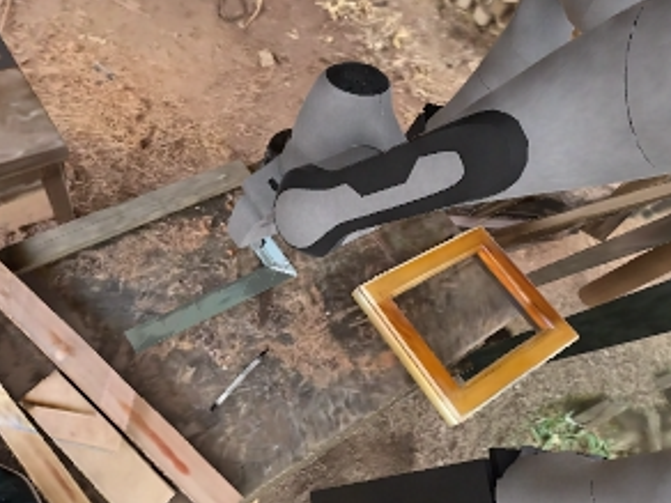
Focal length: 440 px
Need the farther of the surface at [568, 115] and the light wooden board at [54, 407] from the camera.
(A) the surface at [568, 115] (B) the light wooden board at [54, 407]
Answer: B
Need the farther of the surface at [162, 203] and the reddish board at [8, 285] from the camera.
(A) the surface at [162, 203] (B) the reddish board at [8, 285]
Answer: A
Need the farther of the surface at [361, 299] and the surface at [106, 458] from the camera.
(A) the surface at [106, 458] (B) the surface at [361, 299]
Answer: B
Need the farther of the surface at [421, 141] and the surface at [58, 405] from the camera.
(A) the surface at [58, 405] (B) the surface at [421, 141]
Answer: A
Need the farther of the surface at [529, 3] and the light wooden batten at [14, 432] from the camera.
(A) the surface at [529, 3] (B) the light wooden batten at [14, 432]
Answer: A
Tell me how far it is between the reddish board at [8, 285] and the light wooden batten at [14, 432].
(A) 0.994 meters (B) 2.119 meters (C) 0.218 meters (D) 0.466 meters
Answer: C
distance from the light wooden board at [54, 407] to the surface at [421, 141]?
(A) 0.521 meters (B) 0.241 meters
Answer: A
